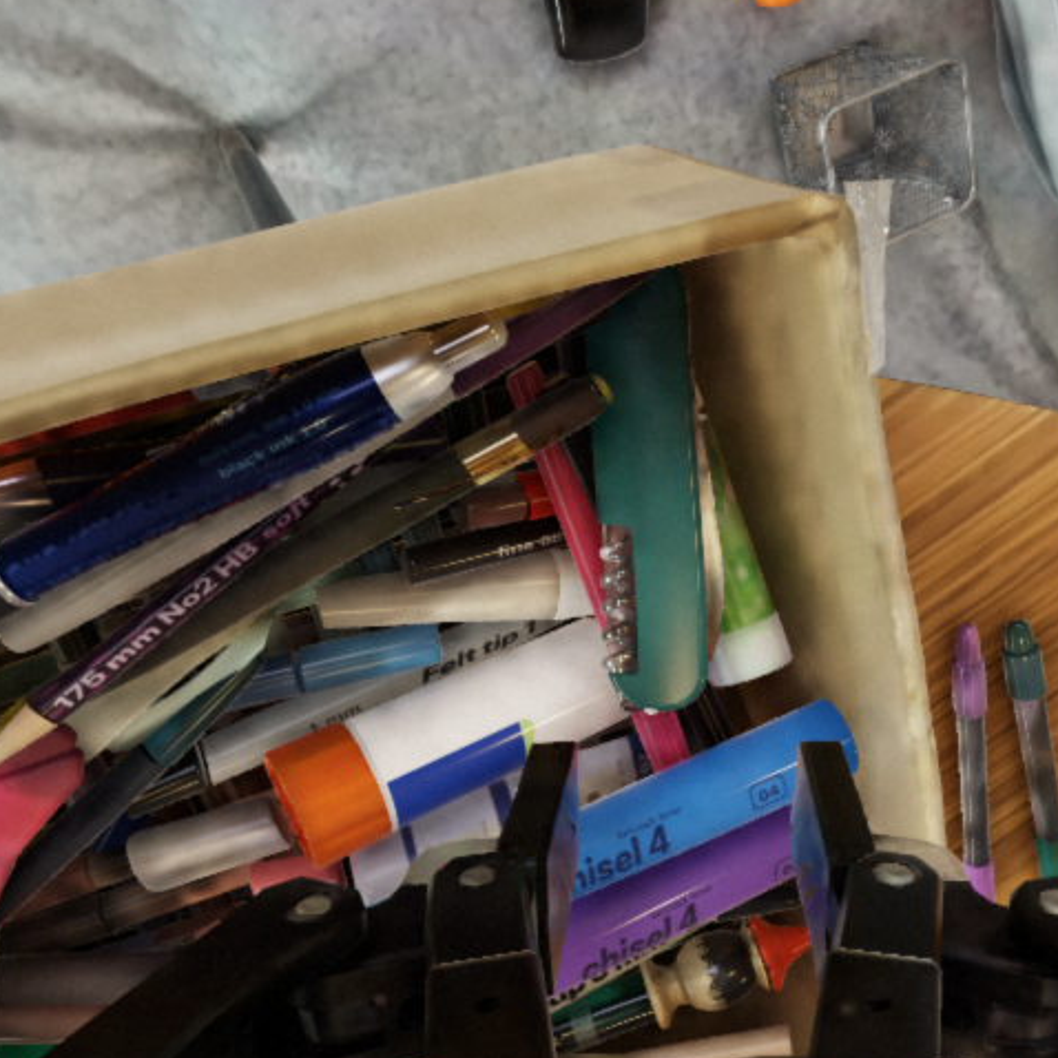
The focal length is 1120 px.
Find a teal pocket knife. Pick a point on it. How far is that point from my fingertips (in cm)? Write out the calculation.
Where the fingertips would meet: at (685, 793), depth ≈ 18.3 cm
Teal pocket knife: at (654, 463), depth ≈ 22.1 cm
Ahead = object depth − fingertip depth = 22.1 − 18.3 = 3.8 cm
Right of the fingertips ≈ -0.6 cm
Down from the fingertips ≈ -5.8 cm
Total distance = √(ahead² + right² + down²) = √(3.8² + (-0.6)² + (-5.8)²) = 7.0 cm
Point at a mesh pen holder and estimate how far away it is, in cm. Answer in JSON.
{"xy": [839, 107], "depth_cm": 64.1}
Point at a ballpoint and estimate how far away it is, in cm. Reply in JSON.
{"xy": [191, 472], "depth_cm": 17.9}
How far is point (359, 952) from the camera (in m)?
0.131
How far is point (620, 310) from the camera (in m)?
0.219
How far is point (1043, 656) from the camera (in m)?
0.346
